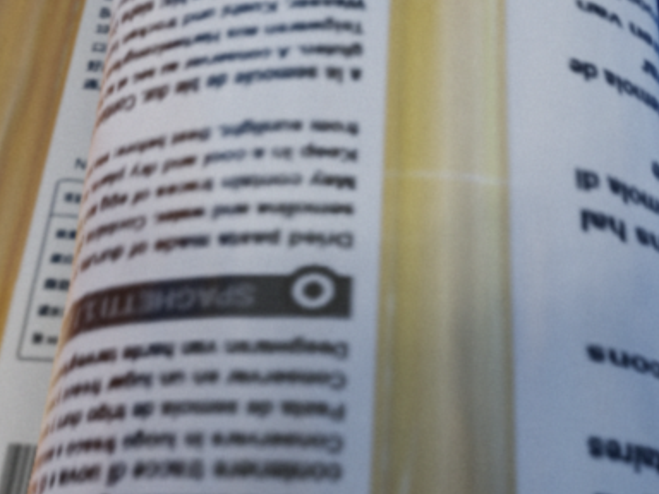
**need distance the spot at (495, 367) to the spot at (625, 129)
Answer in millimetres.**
32

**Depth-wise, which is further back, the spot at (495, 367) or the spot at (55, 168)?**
spot at (55, 168)

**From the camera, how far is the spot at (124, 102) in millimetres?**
105

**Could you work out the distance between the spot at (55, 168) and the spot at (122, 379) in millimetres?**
78

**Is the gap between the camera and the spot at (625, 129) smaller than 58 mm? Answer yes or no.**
no

